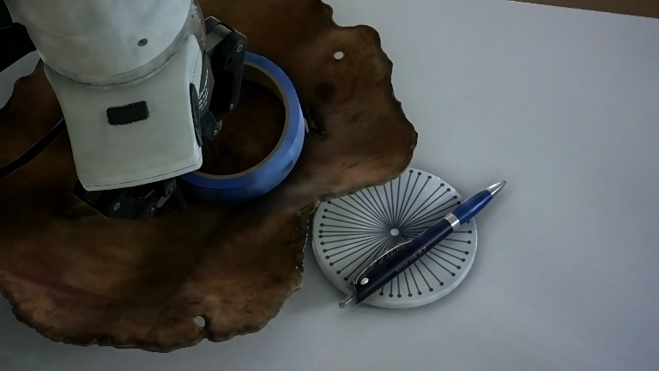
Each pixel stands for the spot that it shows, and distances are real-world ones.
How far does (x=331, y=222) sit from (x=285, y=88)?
3.49 inches

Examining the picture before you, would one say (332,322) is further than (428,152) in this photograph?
No

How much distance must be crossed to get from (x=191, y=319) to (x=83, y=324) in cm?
6.2

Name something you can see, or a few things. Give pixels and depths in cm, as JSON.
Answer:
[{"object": "dark blue pen", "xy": [474, 205], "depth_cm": 118.5}, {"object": "blue tape roll", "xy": [214, 185], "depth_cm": 116.6}]

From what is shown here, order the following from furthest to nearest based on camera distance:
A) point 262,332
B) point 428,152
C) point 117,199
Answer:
point 428,152 > point 262,332 > point 117,199

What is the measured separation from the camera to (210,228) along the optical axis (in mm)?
1172

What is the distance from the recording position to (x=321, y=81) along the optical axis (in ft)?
3.979

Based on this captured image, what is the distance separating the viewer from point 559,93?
1.261 metres

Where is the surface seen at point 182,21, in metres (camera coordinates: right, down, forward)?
(-0.074, -0.083, 0.966)

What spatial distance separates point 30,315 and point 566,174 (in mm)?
359

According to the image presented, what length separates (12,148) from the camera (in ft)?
3.872

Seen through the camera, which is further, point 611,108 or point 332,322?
point 611,108

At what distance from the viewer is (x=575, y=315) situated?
45.85 inches

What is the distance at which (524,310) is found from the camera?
1165mm

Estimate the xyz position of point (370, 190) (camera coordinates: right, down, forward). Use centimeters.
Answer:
(2.6, 0.3, 120.1)

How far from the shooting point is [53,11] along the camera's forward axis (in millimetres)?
904

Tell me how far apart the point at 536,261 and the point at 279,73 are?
19.8 cm

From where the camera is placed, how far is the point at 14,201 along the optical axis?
116.5cm
